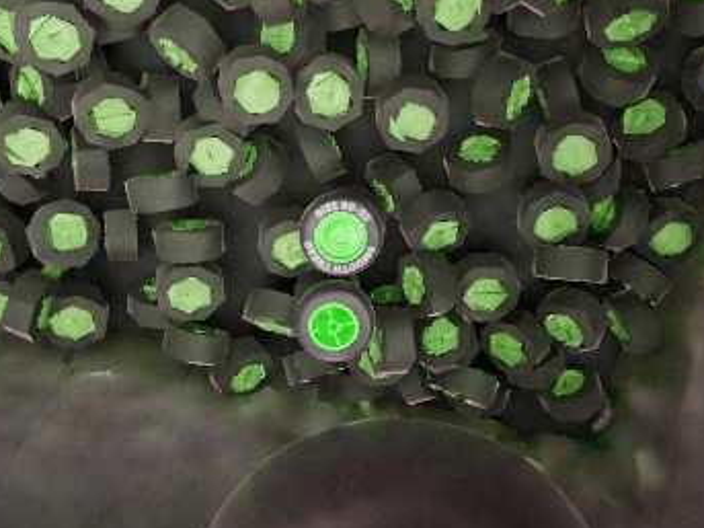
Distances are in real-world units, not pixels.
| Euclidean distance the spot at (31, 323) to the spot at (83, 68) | 0.17 m |
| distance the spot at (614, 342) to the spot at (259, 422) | 0.29 m |
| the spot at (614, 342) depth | 0.58 m |
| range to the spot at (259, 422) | 0.52 m |
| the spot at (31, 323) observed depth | 0.47 m |
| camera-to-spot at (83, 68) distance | 0.47 m |
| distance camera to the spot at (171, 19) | 0.44 m |
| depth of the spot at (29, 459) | 0.41 m |
